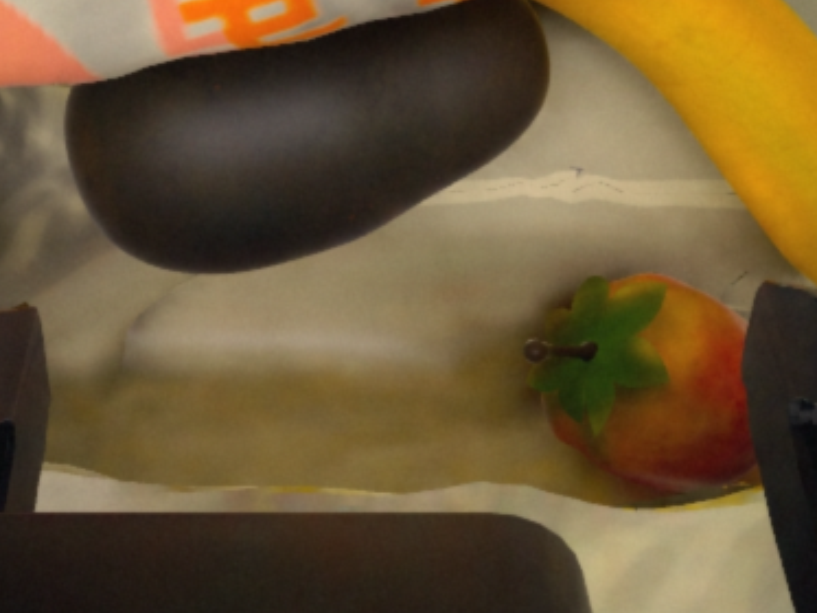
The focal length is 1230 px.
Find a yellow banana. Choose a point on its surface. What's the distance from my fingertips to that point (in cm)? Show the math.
Where the fingertips would meet: at (404, 354), depth ≈ 14.4 cm
Yellow banana: at (767, 55), depth ≈ 22.1 cm
Forward = object depth − fingertip depth = 22.1 − 14.4 = 7.7 cm
Right of the fingertips ≈ 6.8 cm
Down from the fingertips ≈ -4.9 cm
Distance = √(forward² + right² + down²) = √(7.7² + 6.8² + (-4.9)²) = 11.4 cm
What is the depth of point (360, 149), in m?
0.209
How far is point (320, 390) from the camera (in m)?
0.308
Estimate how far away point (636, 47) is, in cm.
21.8
